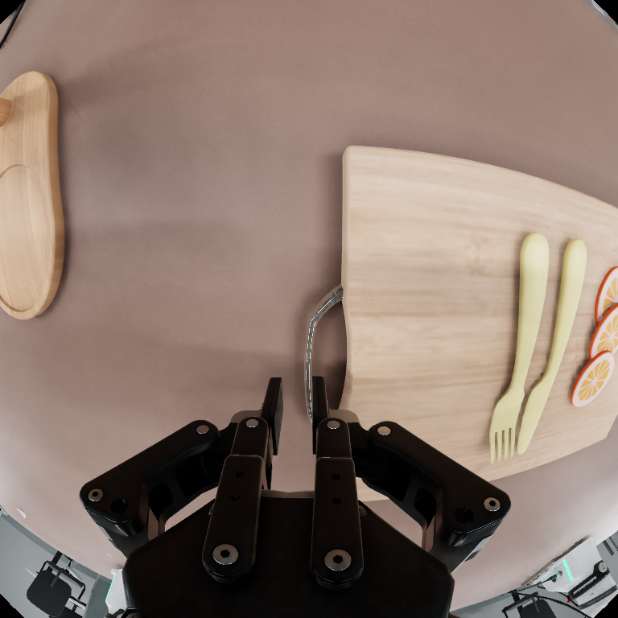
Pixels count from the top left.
**Need depth of the toy knife at pixel 563,328 from the camera. [m]**
0.136 meters.

**How much distance separates the camera from the spot at pixel 222,54, in m?**
0.118 meters.

**For this image, determine the depth of the toy fork at pixel 532,306. [m]**
0.131 meters.

**So how far away from us is the spot at pixel 43,198 in this picture, in m?**
0.132 meters.

**Has the spot at pixel 339,187 got more than 0.34 meters of space between it and the camera? Answer yes or no.**
No.

**How far apart are the toy fork at pixel 532,306 and the toy knife at pixel 563,328 in real space, point to point, in m?**
0.041 meters.

